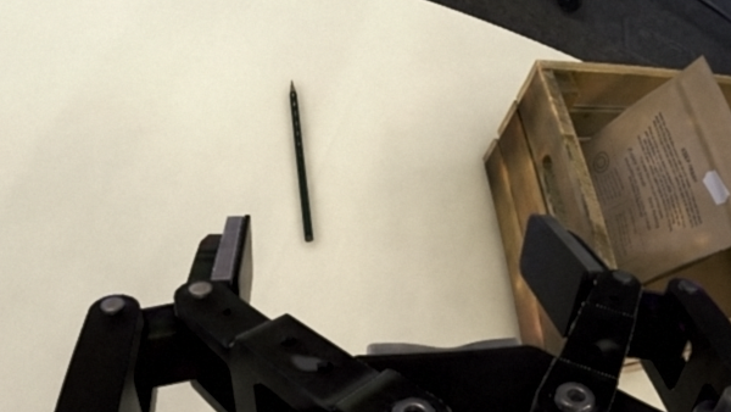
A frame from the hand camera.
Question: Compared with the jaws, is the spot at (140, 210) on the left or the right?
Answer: Easy: left.

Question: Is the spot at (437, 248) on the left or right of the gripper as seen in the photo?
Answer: That's right.

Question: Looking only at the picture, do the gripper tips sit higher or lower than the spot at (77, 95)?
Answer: The gripper tips are lower in the picture.

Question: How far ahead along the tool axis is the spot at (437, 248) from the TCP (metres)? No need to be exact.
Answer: The spot at (437, 248): 0.23 m.

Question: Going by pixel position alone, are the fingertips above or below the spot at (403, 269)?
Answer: In the 2D image, the fingertips are above the spot at (403, 269).

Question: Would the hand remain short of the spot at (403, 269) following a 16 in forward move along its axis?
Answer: no

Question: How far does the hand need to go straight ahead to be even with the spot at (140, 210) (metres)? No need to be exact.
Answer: That'd be 0.25 m.

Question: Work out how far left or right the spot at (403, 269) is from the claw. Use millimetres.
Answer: Just about 56 mm right.

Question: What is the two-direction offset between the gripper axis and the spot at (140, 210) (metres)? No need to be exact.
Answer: Aligning the claw with the spot at (140, 210) in the gripper's frame takes 0.17 m left and 0.11 m down.

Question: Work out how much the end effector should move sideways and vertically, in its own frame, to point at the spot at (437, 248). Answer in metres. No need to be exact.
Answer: Move the gripper 0.09 m right and 0.14 m down.

